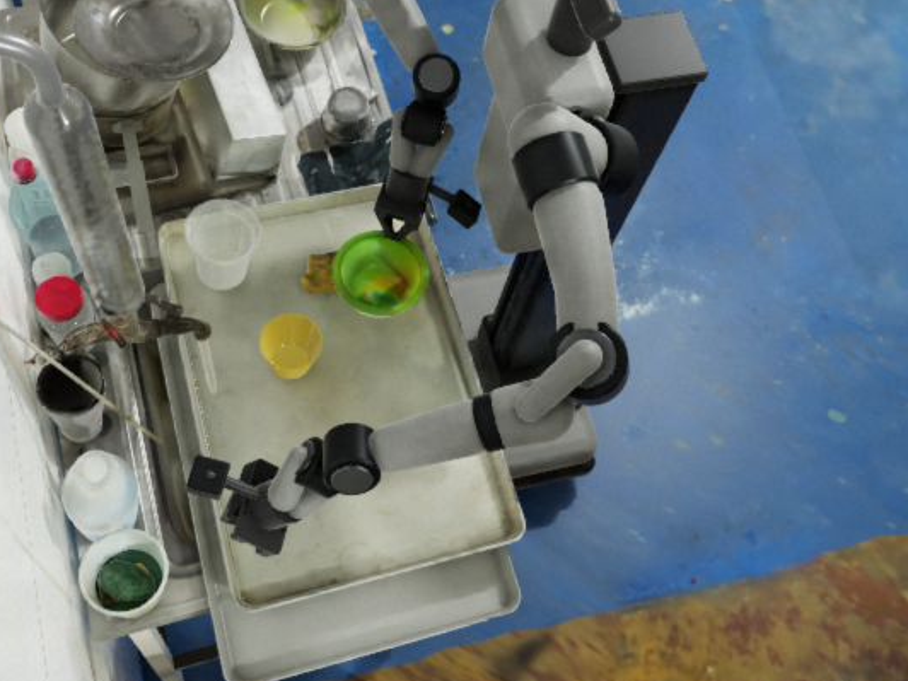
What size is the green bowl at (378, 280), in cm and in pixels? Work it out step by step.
Actual span ≈ 13.7 cm
Edge pixels: (332, 273), (427, 273)
Span in the image = 427 - 332 = 95 px
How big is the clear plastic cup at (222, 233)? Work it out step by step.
Actual span ≈ 13.6 cm
Edge pixels: (222, 200), (222, 289)
Span in the image = 289 - 200 = 89 px
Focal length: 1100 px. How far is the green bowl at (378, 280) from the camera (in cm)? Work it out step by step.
Depth = focal length × actual span / span in the image = 1100 × 13.7 / 95 = 158.6 cm
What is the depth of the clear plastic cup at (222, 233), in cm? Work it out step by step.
Depth = focal length × actual span / span in the image = 1100 × 13.6 / 89 = 168.1 cm
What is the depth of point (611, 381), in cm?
116.2
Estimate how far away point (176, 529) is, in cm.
155.4
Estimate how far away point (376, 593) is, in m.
1.52
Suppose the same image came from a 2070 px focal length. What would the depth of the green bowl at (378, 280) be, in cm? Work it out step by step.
Depth = focal length × actual span / span in the image = 2070 × 13.7 / 95 = 298.5 cm
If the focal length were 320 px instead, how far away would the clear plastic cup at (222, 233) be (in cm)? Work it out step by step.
Depth = focal length × actual span / span in the image = 320 × 13.6 / 89 = 48.9 cm
